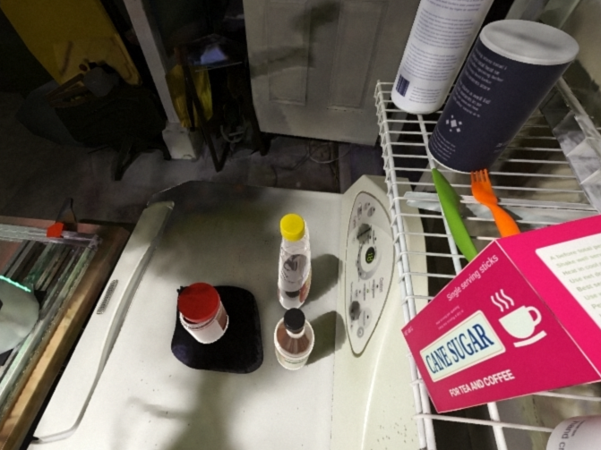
How far does the dark blue canister seen at (499, 79) sit from the clear bottle seen at (291, 290)? In centimeters, please.
38.9 centimeters.
what depth is the clear bottle seen at (291, 290) at
In centimeters, please.
51.7 centimeters.
Based on this photo, what's the distance between the spot at pixel (54, 292) and the white bottle seen at (424, 72)? In centimeters, please.
86.1 centimeters.
Is the white bottle seen at (424, 72) nearer to the camera than the dark blue canister seen at (499, 79), or the other way round?
The dark blue canister.
If I'm looking through this camera, how far away is the spot at pixel (4, 443)? In centimeters, please.
49.0 centimeters.
The spot at pixel (505, 333) closer than the spot at pixel (2, 401)? Yes or no?
Yes.
Which has the larger depth value, the spot at pixel (593, 68) or the spot at pixel (513, 49)?
The spot at pixel (593, 68).
